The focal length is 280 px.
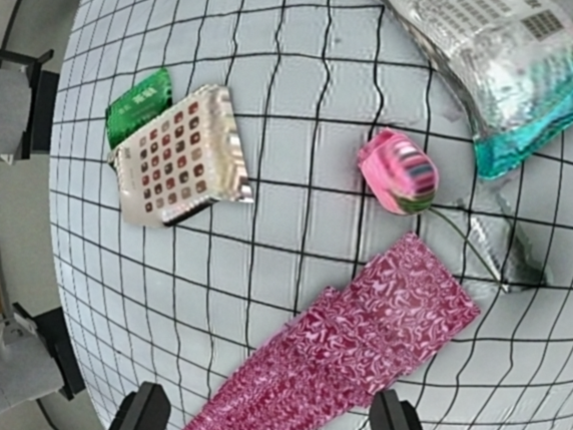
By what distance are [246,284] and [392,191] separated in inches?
5.23

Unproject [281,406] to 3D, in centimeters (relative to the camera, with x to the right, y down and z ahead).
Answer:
(-0.4, 17.8, 22.0)

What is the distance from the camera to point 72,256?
0.30m

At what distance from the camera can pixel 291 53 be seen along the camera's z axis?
0.18m

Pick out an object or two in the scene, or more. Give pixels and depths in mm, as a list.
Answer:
- green packet (147, 103): 225 mm
- pink strip (248, 407): 232 mm
- flat rectangular packet (159, 176): 226 mm
- pink rose flower (408, 195): 142 mm
- pink patterned rectangle (410, 274): 177 mm

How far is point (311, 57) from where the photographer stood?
0.18m

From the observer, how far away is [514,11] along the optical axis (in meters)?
0.10

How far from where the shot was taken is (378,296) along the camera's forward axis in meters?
0.18

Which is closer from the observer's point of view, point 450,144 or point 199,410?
point 450,144

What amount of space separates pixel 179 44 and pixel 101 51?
135mm

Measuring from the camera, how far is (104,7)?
0.24m

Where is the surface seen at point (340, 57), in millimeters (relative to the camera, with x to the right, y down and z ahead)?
(38, -111, 174)

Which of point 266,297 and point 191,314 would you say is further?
point 191,314

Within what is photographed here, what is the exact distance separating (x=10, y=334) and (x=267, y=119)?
673 mm

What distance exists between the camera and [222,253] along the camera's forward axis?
0.22 m

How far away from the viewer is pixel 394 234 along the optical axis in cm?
18.0

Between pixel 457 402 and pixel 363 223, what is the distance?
187 mm

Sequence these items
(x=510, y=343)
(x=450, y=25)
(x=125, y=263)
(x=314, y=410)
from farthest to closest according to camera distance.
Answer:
(x=125, y=263), (x=314, y=410), (x=510, y=343), (x=450, y=25)
